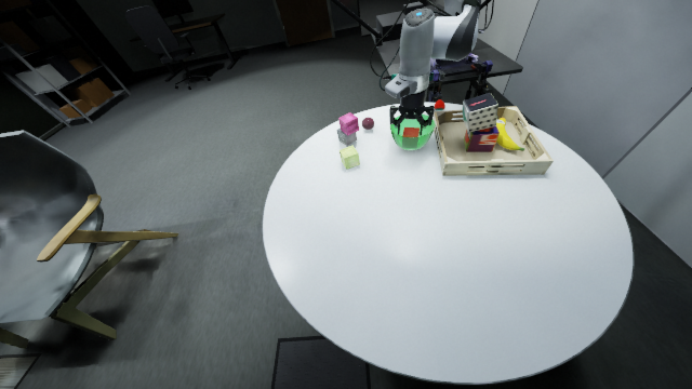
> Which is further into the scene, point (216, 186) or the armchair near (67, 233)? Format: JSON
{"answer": "point (216, 186)"}
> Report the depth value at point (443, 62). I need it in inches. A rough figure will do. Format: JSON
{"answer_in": 46}
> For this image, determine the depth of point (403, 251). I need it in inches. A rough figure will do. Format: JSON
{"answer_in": 22}
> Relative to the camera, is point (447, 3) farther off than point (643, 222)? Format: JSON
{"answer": false}
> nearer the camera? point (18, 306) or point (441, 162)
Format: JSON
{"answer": "point (441, 162)"}
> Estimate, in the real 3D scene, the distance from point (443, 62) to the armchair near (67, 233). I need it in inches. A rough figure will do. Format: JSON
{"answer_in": 81}
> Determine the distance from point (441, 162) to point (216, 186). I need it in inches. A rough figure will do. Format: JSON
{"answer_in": 78}
